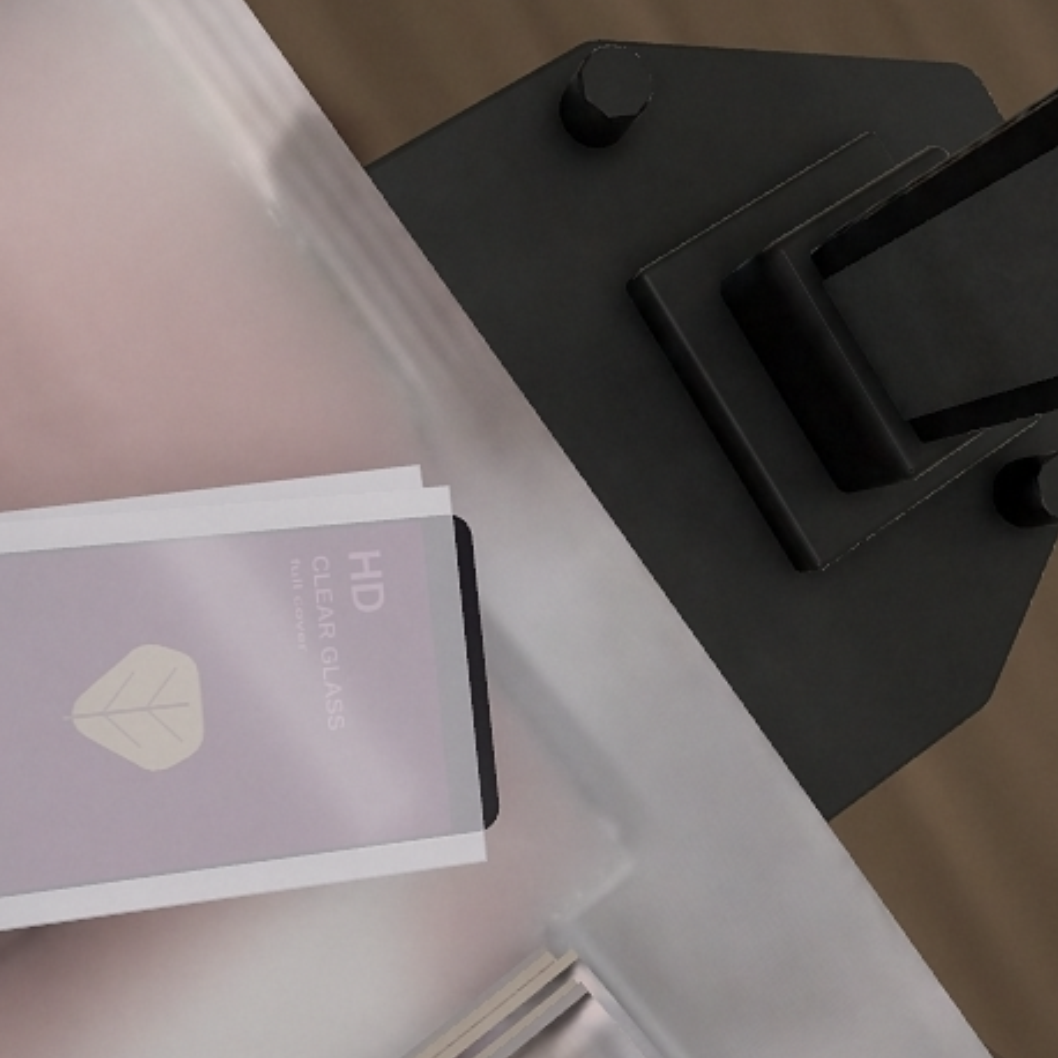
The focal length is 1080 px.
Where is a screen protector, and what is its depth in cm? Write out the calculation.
Position in the image: (472, 604)
Edges: (461, 517), (492, 824)
Size in the image = sqrt((492 - 461)^2 + (824 - 517)^2) = 309 px
Actual size ≈ 7.2 cm
Distance from the camera = focal length * actual size / size in the image = 1080 * 7.2 / 309 = 25.2 cm
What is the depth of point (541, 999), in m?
0.263
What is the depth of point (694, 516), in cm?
78.2
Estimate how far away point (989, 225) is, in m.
0.546
